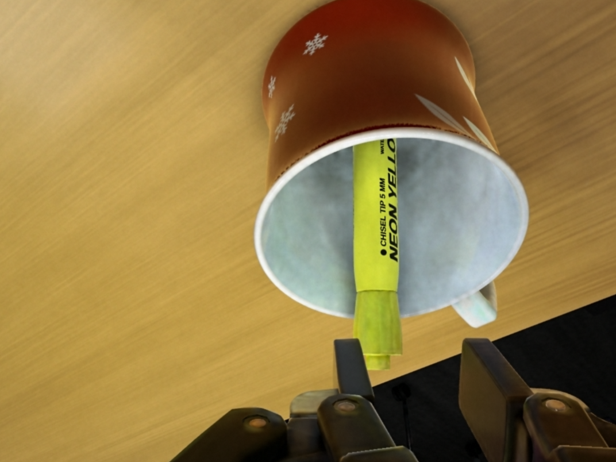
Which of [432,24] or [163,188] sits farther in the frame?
[163,188]

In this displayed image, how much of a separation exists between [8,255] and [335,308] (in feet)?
0.708

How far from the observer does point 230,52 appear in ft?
0.808

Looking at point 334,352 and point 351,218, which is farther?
point 351,218

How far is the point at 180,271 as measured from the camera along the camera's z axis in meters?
0.350

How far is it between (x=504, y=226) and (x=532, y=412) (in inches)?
3.84

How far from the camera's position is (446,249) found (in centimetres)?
23.4

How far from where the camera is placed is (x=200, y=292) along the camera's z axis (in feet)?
1.197

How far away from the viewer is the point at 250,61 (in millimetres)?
250

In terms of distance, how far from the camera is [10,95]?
0.259m

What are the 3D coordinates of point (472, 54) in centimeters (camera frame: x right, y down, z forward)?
(7.0, -7.5, 25.0)

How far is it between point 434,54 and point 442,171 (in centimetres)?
6.2

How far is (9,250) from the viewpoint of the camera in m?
0.333

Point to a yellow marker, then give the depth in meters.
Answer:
(380, 233), 0.218 meters

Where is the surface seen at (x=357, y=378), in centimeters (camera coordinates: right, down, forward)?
(1.2, 3.5, 13.8)

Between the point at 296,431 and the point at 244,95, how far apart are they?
0.581 feet

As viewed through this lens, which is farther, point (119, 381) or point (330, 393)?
point (119, 381)

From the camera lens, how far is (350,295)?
0.760ft
